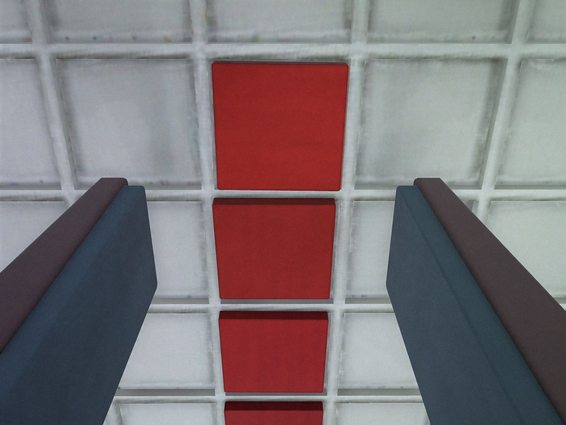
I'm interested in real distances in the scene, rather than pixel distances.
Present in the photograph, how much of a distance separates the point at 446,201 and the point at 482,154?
1.57 inches

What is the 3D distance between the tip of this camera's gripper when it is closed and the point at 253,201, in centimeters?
2.2

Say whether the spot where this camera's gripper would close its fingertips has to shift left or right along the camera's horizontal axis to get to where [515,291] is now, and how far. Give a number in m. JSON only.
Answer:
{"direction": "right", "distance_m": 0.026}

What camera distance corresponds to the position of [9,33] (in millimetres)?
93

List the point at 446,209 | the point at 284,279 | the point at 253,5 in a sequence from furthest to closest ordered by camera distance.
1. the point at 284,279
2. the point at 253,5
3. the point at 446,209

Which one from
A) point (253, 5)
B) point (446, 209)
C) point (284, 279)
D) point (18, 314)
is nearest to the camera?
point (18, 314)

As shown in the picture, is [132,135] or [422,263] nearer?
[422,263]

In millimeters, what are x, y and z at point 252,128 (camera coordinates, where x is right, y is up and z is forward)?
(-6, 17, 98)

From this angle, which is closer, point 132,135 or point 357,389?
point 132,135

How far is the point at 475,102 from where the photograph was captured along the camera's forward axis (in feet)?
0.325

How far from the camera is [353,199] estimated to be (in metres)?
0.105

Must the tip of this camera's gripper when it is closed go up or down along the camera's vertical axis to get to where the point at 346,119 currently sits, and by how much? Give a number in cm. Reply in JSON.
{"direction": "up", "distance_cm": 2.2}

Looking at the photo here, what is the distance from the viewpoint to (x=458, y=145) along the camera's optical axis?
103 mm

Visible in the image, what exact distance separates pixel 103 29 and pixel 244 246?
2.01 inches

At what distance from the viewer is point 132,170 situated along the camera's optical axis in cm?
10.5

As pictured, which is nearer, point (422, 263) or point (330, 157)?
point (422, 263)

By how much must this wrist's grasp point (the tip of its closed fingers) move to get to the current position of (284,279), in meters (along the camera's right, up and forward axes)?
(0.002, -0.011, 0.030)

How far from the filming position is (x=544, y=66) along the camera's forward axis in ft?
0.315

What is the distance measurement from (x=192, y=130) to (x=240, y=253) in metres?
0.029

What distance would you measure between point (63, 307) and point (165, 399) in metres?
0.091

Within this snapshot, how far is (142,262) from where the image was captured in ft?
0.252

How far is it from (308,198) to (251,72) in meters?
0.028

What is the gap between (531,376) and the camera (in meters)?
0.041

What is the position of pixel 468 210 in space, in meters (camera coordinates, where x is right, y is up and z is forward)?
(0.025, 0.000, 0.068)

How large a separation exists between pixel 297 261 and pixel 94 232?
0.179 ft

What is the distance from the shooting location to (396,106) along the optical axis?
0.326 feet

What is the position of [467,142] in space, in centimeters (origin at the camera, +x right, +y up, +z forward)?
(3.8, 1.5, 10.3)
